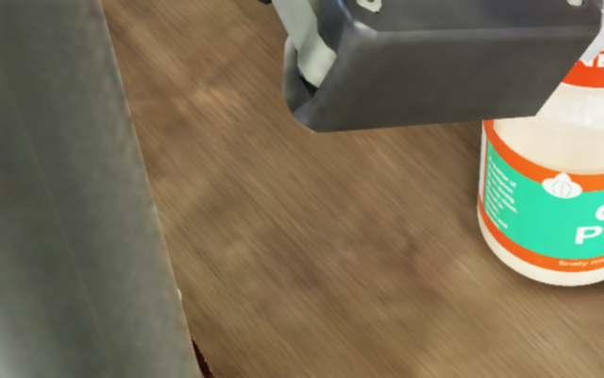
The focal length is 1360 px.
If I drew a straight line from pixel column 16, row 108 to pixel column 558, row 194, how long would it be (millimetres)?
Answer: 256
Which sits in front relative to the camera, pixel column 555, row 224 or pixel column 16, row 108?
Answer: pixel column 16, row 108
Distance from camera to pixel column 159, row 310: does it exceed 120 millimetres? True or false?
Answer: true
How far into the scene is pixel column 73, row 255, counting from the camera (millimetres)?
Answer: 141
What is the depth value of pixel column 14, row 352 (millimetres)?
Answer: 152
